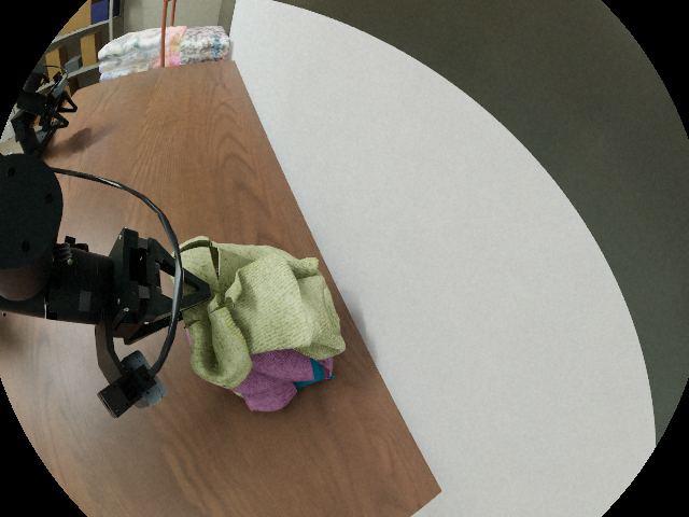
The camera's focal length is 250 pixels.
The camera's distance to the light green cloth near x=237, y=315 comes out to 229 millimetres.
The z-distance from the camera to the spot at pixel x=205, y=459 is 220 millimetres.
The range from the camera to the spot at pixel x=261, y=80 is 560 millimetres.
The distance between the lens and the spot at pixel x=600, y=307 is 103 millimetres.
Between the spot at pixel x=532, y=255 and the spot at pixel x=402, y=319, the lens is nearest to the spot at pixel x=532, y=255.
